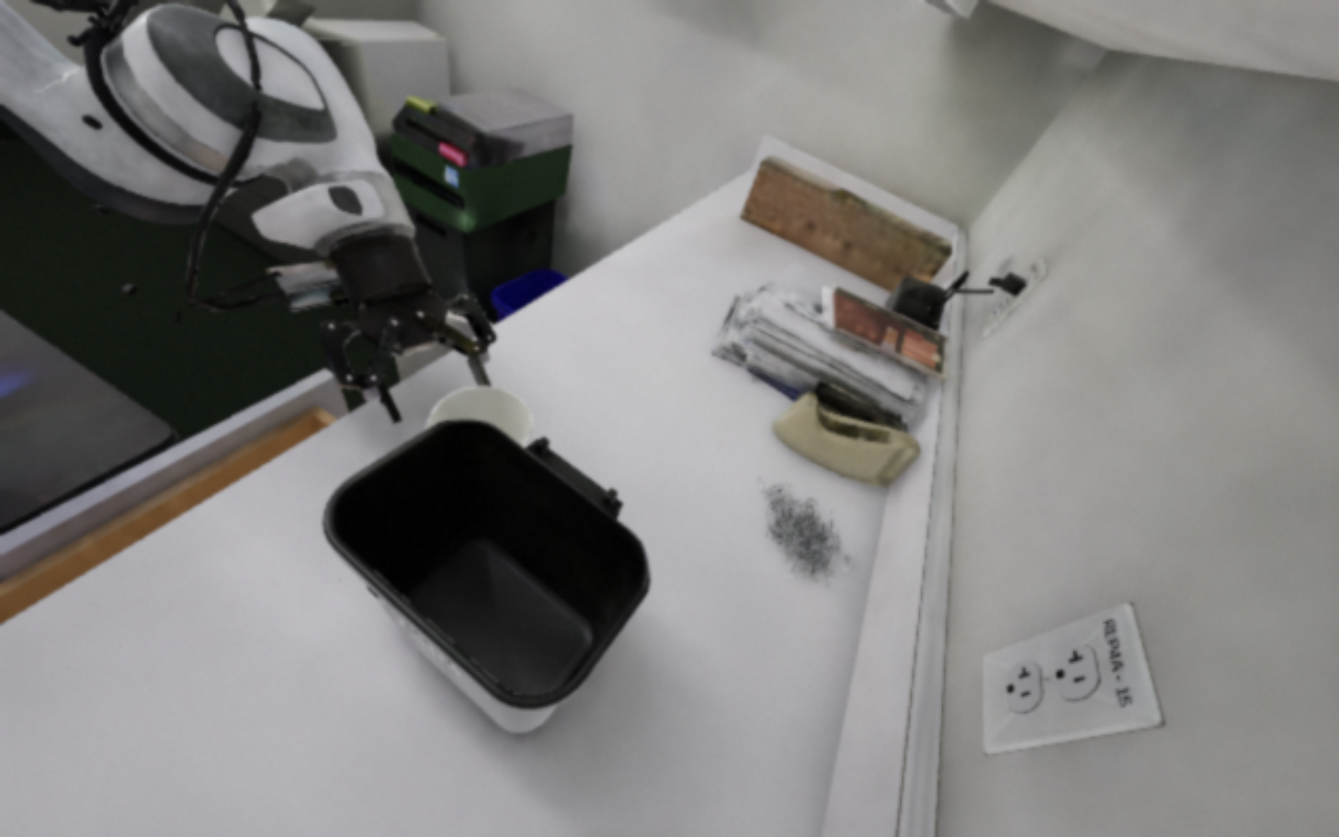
What's the spatial distance between the tape dispenser at pixel [890, 465] and the black landfill bin at pixel [540, 566]? [cm]
46.5
Wider than 4 cm? I mean the tape dispenser. (yes/no)
Yes
Give the true size of the tape dispenser along its longest axis. [cm]
18.4
Quick one: the black landfill bin at pixel [540, 566] or the long brown block, which is farther out from the camera?
long brown block
